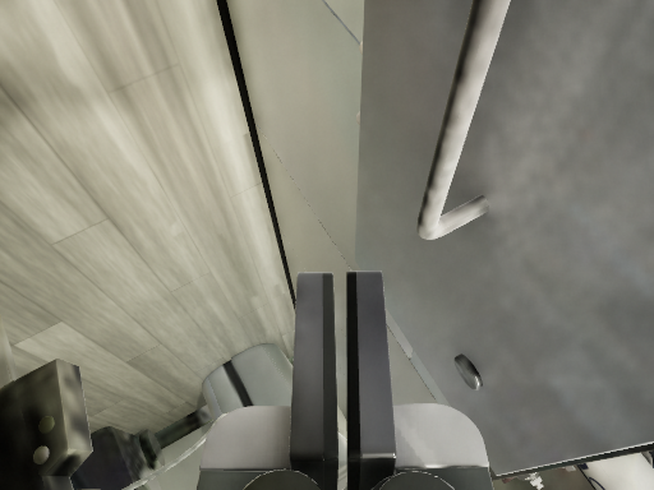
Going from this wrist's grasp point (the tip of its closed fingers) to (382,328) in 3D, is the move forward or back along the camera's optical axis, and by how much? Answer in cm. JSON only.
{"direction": "back", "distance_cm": 2.1}

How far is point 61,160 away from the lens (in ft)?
3.141

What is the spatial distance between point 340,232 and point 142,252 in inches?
25.80

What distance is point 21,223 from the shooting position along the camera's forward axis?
1032 mm

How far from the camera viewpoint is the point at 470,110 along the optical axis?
11.2 centimetres

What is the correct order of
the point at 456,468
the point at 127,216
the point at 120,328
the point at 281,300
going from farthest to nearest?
the point at 281,300 > the point at 120,328 > the point at 127,216 > the point at 456,468

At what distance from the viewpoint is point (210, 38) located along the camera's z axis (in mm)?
911

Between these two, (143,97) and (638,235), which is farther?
(143,97)

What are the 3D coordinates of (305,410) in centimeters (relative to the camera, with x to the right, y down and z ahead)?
(-0.3, 2.3, 7.2)

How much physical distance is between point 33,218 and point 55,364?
3.383 feet

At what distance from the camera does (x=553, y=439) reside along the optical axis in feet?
0.700

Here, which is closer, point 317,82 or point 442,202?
point 442,202

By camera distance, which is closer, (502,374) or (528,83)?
(528,83)

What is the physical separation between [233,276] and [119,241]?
1.622 feet

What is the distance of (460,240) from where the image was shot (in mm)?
205

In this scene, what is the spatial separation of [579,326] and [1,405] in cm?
16.9

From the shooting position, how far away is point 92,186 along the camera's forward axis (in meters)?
1.050

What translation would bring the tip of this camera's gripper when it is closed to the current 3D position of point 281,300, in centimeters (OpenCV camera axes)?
(-18.2, 21.0, 195.7)

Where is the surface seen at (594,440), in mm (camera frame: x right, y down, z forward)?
(94, 69, 183)

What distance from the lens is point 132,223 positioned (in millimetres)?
1208

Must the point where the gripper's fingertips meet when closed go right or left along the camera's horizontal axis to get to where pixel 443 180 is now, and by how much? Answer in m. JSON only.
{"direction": "right", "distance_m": 0.028}

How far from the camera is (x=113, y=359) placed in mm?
1716

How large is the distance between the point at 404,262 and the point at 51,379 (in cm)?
18.1

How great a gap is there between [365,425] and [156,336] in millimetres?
1794

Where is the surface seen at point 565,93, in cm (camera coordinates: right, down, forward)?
(5.5, -3.5, 12.0)

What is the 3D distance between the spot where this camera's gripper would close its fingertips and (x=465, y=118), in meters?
0.049

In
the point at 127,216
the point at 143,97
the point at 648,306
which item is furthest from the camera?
the point at 127,216
